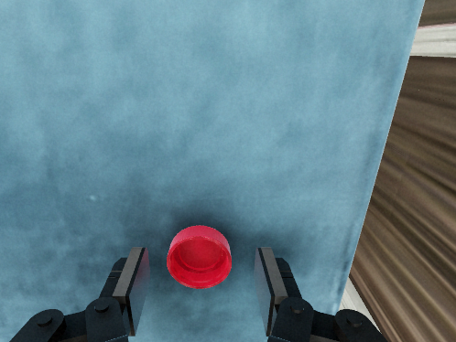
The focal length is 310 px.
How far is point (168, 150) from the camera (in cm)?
14.3
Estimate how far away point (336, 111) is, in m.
0.134
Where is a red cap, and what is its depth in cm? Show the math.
Location: (210, 252)
Edge pixels: (166, 256), (231, 256)
Span in pixels = 231 - 166 = 65 px
True span ~ 3.2 cm
Depth = focal length * true span / span in pixels = 310 * 3.2 / 65 = 15.3 cm
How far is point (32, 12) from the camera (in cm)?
11.9
